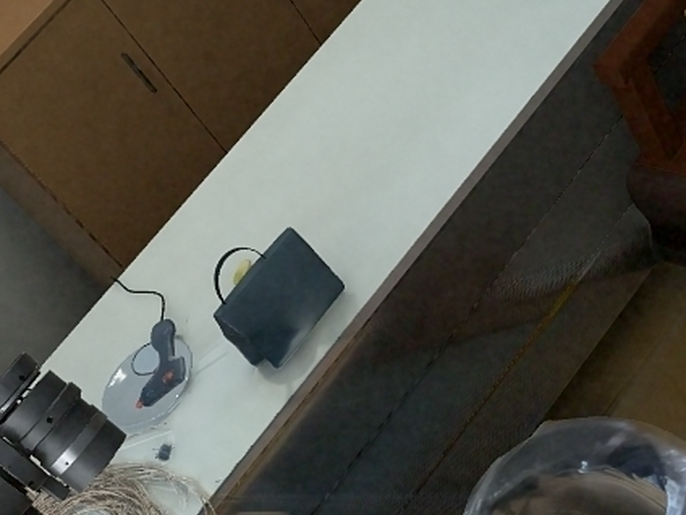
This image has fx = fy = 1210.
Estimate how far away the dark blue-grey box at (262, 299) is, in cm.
198.4
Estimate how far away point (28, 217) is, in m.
3.330
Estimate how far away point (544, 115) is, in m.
2.137
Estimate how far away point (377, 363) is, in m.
2.049
